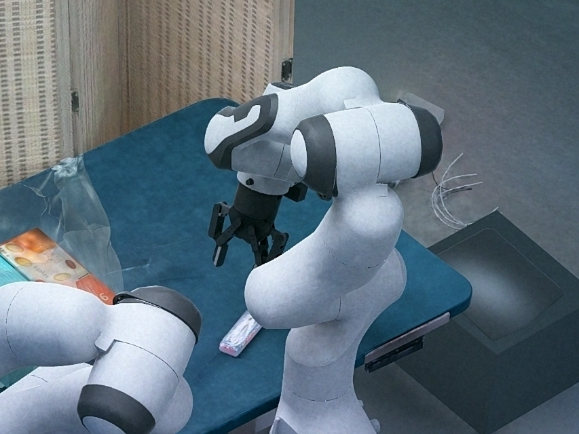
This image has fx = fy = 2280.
sensor-to-white rectangular box at column 239, row 340 distance (meters)	3.8
estimated depth of the surface at column 195, row 410 (meters)	3.7
camera depth of the surface at column 368, row 197 (meters)	3.2
estimated 3D distance, the white rectangular box at column 239, row 340 to the surface at column 167, row 84 (meters)	1.0
the surface at column 352, row 146 depth from viewpoint (meters)	3.2
the surface at column 324, row 125 depth from viewpoint (meters)	3.2
the surface at column 167, row 84 camera range (meters)	4.7
more remote of the surface at column 157, row 382 and the surface at column 391, row 302	surface at column 391, row 302
